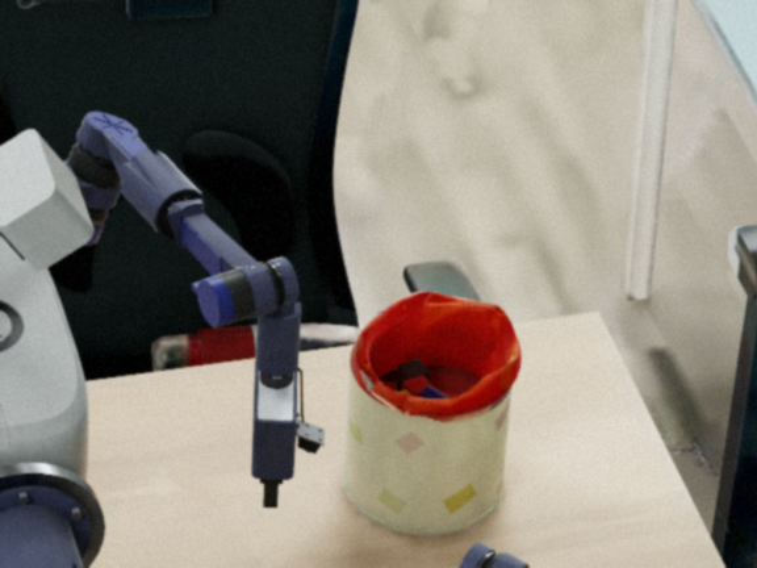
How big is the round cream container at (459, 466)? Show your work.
True size: about 27.9 cm
Edge pixels: (412, 533), (444, 294)
Size in pixels = sqrt((444 - 412)^2 + (533 - 294)^2) = 241 px
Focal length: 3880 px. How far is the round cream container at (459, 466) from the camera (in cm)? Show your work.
Depth = focal length * true size / size in pixels = 3880 * 27.9 / 241 = 449.2 cm
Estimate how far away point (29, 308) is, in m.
3.743
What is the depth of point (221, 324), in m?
4.126
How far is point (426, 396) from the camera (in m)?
4.442
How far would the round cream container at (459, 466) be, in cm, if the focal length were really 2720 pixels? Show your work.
Depth = focal length * true size / size in pixels = 2720 * 27.9 / 241 = 314.9 cm
